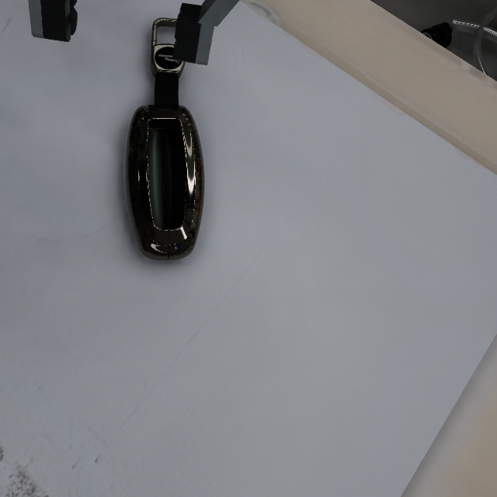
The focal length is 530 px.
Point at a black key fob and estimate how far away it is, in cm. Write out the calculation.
Location: (172, 149)
Edges: (126, 139), (200, 139)
Span in the image = 200 - 126 = 74 px
Physical span ≈ 4.0 cm
Depth = focal length * physical span / span in the image = 530 * 4.0 / 74 = 28.6 cm
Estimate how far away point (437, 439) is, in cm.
27.5
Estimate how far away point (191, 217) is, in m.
0.268
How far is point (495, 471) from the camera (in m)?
0.272
